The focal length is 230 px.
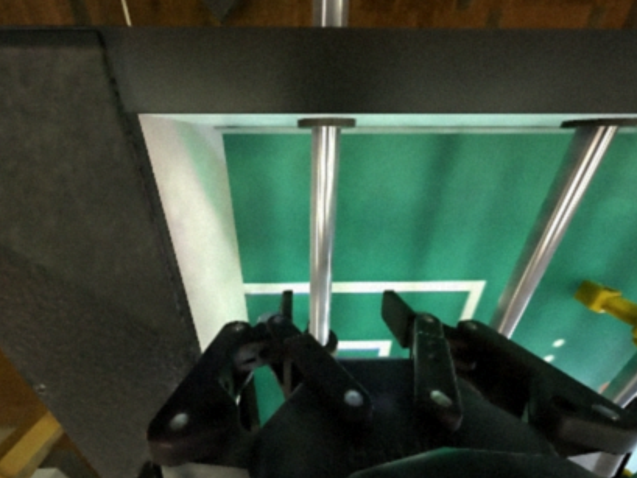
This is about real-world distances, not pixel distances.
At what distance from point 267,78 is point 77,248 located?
0.116 m

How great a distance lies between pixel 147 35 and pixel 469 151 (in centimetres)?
23.1

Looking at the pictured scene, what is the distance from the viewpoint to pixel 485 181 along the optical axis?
22.9 centimetres

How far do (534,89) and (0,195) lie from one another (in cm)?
22.3

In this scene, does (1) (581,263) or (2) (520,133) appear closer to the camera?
(2) (520,133)

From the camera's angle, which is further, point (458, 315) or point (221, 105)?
point (458, 315)

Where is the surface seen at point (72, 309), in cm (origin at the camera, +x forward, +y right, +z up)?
(11.4, -13.5, -3.9)

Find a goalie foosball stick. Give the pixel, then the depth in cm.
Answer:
(323,239), 14.4 cm

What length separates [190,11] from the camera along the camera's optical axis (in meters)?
0.736

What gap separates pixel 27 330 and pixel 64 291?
0.042 meters

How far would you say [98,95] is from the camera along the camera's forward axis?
84 millimetres

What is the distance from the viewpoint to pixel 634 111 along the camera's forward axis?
0.354 ft

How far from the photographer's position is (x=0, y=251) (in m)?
0.100

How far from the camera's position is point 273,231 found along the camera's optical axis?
8.94 inches

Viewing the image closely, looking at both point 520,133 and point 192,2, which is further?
point 192,2

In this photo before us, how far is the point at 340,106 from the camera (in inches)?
3.79

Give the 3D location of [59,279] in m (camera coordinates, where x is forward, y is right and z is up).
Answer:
(0.108, -0.133, -0.022)

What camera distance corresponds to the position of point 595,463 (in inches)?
2.72
